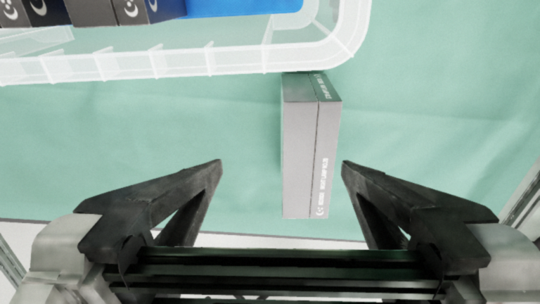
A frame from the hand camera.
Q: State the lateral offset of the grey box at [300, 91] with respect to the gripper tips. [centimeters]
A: 1.9 centimeters right
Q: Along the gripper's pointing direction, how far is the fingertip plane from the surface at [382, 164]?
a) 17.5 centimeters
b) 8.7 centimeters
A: a)
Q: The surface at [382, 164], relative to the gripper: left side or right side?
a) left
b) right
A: b)
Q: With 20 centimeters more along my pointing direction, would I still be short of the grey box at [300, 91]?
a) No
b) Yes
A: a)
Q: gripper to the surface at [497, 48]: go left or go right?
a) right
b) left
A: a)
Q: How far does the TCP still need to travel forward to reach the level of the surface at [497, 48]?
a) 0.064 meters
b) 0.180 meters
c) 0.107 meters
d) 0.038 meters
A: b)
